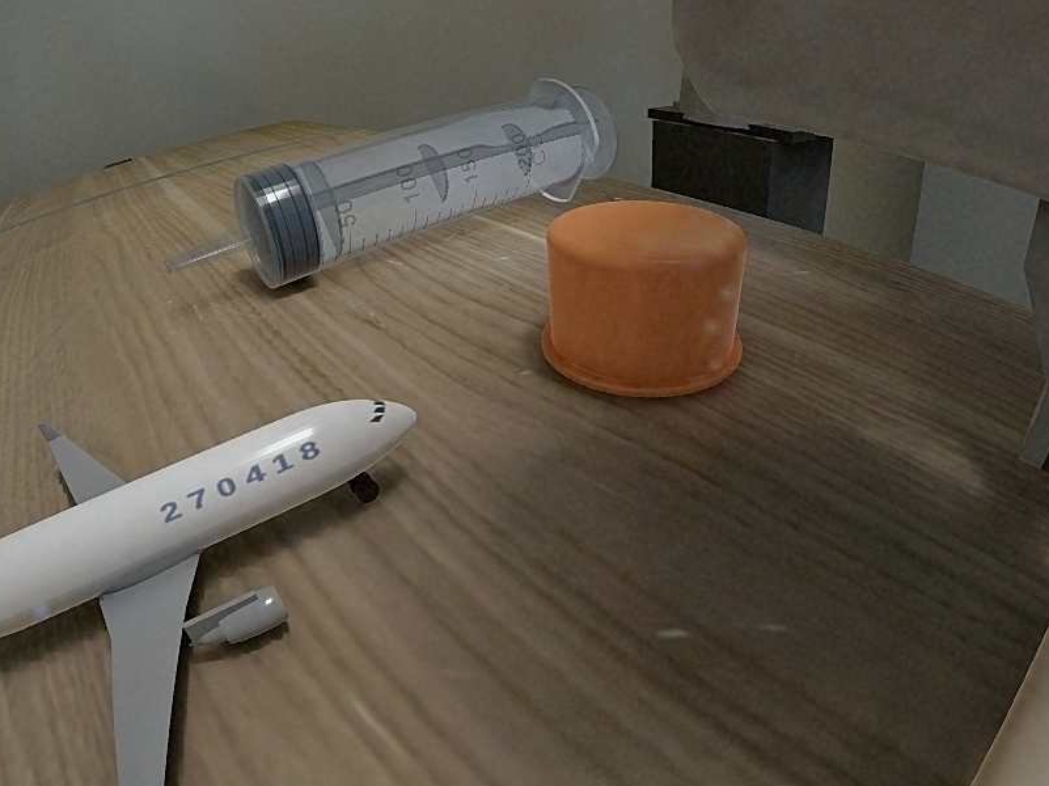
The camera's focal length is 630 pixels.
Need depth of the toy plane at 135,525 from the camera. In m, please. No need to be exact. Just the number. 0.09
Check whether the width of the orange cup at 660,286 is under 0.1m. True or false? true
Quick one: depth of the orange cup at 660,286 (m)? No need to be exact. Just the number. 0.15
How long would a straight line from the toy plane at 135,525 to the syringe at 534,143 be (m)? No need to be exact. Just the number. 0.24
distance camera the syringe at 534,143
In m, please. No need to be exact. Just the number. 0.28
